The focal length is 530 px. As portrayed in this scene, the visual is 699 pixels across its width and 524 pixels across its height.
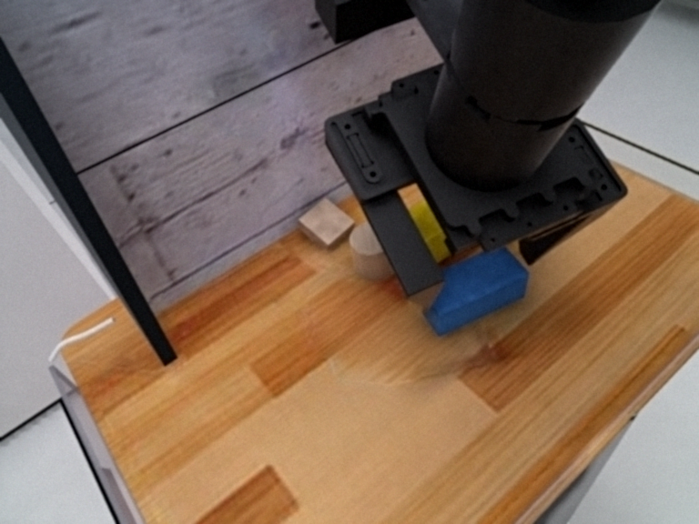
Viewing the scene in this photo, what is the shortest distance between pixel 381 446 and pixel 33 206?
2.826ft

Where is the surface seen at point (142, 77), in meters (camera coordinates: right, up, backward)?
(-0.108, 0.096, -0.277)

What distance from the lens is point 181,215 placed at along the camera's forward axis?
1.117 ft

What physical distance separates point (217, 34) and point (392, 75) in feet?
0.461

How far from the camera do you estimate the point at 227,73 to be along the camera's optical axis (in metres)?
0.304

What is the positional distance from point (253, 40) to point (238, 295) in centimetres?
16.9

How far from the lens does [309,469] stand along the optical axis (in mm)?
290

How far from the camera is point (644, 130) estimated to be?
1.562 meters

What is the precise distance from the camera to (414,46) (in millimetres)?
379

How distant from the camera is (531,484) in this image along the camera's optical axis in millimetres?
270

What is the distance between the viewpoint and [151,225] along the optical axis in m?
0.331

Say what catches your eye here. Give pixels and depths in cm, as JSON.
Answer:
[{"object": "beige block", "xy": [329, 224], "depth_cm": 39.3}]

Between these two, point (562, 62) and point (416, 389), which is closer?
point (562, 62)

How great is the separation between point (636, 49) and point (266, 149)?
6.373 ft

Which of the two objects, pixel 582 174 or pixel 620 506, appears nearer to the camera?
pixel 582 174

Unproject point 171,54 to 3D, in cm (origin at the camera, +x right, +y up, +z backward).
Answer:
(-9.4, 11.0, -27.9)

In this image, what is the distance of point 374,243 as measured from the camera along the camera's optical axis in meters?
0.352

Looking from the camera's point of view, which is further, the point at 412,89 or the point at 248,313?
the point at 248,313
